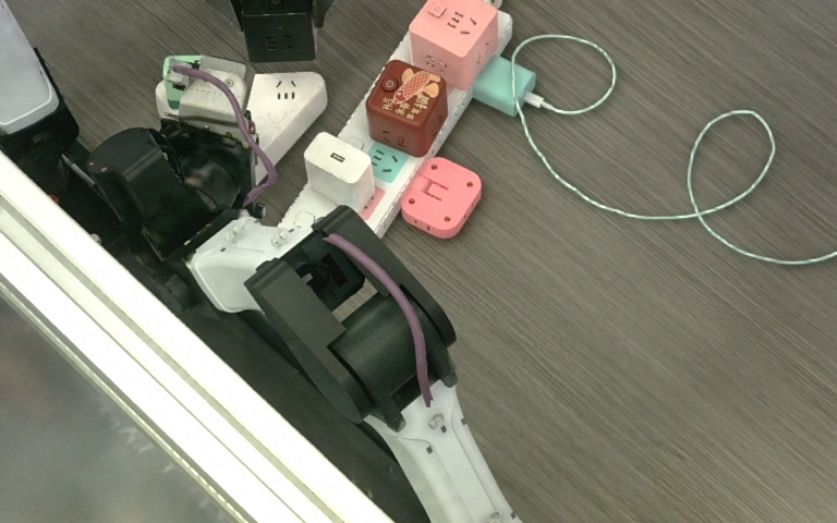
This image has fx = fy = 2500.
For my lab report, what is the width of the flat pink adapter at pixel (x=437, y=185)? 0.06m
